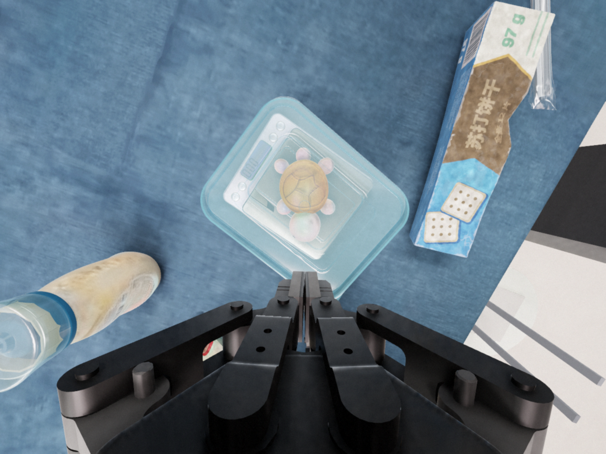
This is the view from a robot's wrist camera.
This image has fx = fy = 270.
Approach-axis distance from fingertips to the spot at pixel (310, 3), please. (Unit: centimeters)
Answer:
About 14.9 cm.
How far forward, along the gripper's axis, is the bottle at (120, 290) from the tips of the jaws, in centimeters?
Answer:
About 7.7 cm.
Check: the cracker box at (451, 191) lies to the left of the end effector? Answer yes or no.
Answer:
No.
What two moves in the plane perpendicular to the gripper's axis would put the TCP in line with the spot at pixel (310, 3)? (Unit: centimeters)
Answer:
Right 0.5 cm, up 22.6 cm.
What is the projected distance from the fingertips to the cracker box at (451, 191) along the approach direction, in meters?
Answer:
About 0.103 m.
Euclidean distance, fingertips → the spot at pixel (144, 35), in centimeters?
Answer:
About 29.3 cm.
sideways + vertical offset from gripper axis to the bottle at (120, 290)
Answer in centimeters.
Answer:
Left 15.9 cm, down 3.3 cm.
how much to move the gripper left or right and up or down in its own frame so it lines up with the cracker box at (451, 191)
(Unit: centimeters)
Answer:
Right 13.1 cm, up 5.0 cm.
